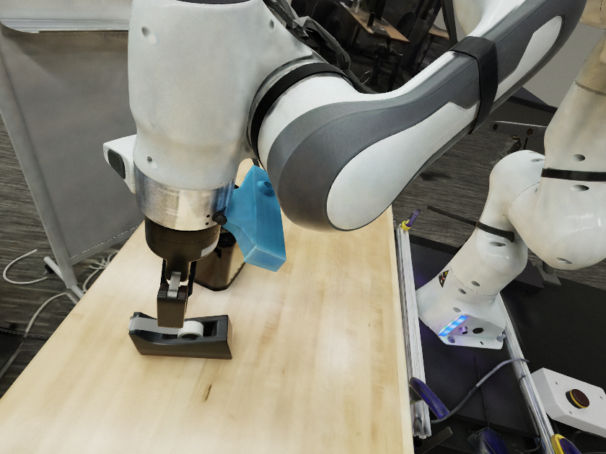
- Is the spot at [551, 261] out past 0.2 meters from the camera? True or false?
= True.
- Work out how far the black tape dispenser at [212, 329] is from the camera's viewpoint. Give it in m. Leave out the unit.
= 0.525
- Determine the distance from the spot at [378, 305] to the spot at [112, 366]. Give it in m. Leave out the unit.
= 0.509
